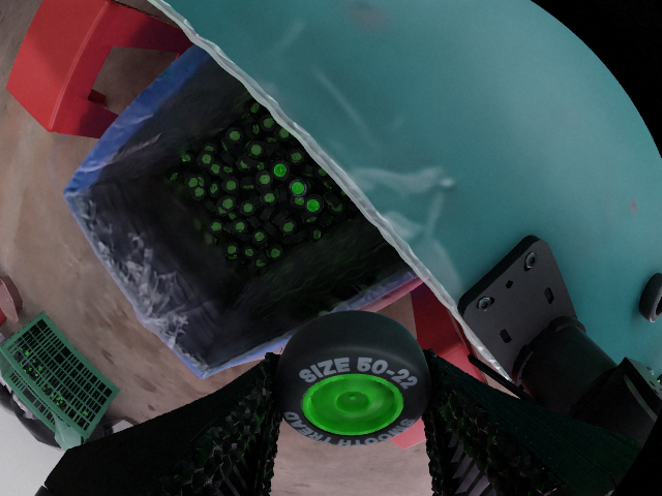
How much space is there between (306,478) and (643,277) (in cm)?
199.8

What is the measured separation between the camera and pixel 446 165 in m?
0.133

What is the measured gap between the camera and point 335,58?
11.6 cm

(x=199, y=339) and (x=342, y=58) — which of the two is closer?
(x=342, y=58)

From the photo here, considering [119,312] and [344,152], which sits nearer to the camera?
[344,152]

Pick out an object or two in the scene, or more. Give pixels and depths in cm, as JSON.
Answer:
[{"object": "black tire", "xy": [364, 344], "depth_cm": 7.2}, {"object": "wheels", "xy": [263, 257], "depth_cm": 78.5}, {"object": "green hub", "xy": [336, 401], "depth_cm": 8.2}]

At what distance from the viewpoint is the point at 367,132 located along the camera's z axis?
0.421 ft

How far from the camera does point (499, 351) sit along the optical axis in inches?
6.41

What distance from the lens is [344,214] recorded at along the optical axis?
0.799 m

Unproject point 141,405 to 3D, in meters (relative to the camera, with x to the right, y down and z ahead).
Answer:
(-1.082, 0.899, 1.217)

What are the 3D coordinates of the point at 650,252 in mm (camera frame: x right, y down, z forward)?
(303, 4, 151)

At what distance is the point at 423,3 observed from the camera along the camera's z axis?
103mm

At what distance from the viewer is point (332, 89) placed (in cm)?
12.1

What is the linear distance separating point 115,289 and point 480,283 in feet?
4.198

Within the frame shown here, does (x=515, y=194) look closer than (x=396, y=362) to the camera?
No

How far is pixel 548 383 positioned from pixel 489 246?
0.328 ft

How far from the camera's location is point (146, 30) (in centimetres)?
38.0

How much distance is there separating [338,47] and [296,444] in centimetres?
163.9
